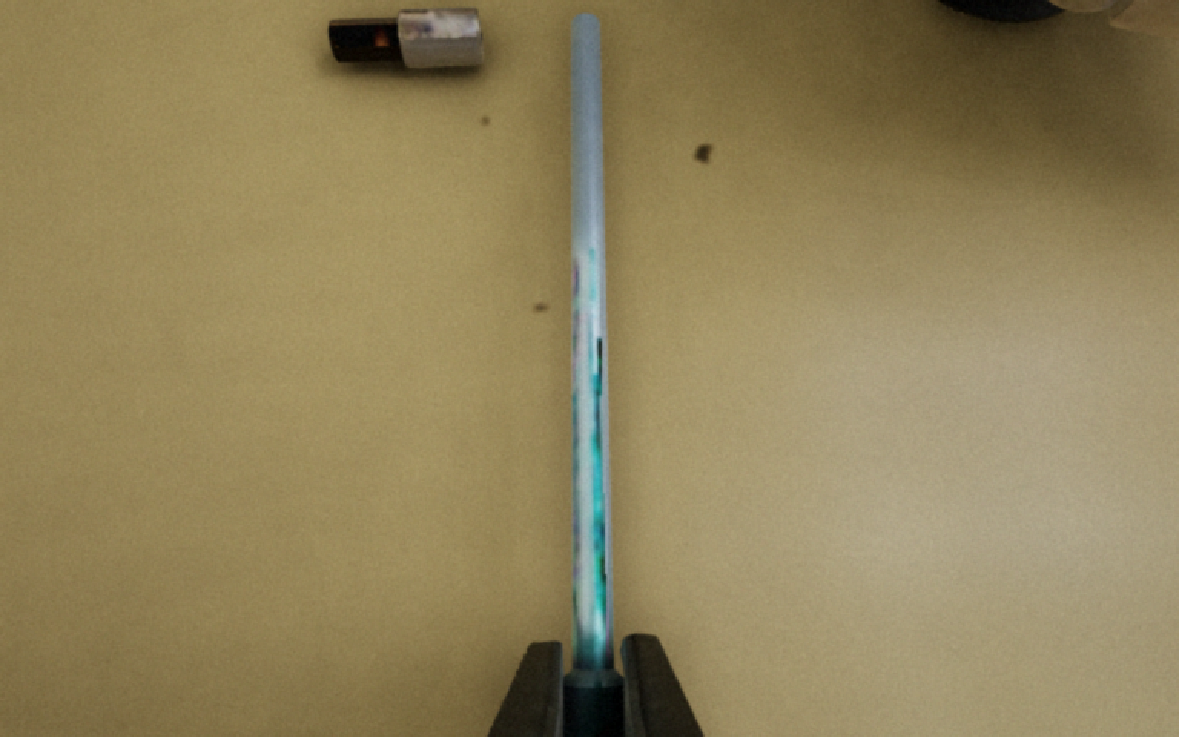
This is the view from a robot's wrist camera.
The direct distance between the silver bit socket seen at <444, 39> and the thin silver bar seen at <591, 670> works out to fourteen centimetres.
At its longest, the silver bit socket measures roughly four centimetres.
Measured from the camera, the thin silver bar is nine centimetres away.
